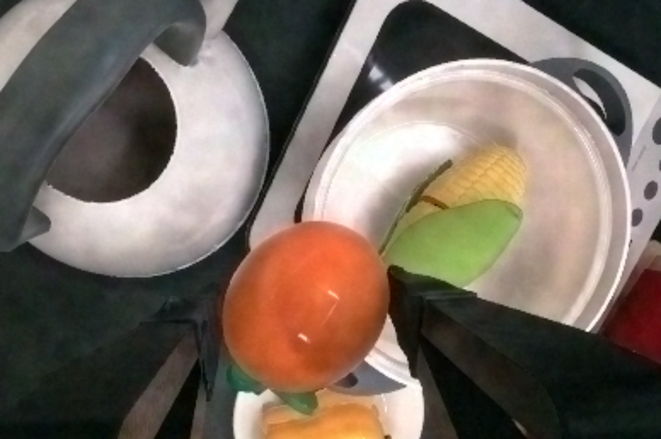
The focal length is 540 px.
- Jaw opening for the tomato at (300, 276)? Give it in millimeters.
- 39mm
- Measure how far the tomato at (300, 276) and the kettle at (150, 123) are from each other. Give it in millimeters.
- 159mm
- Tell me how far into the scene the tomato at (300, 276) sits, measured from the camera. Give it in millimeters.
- 122mm
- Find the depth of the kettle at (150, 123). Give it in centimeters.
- 24.6cm
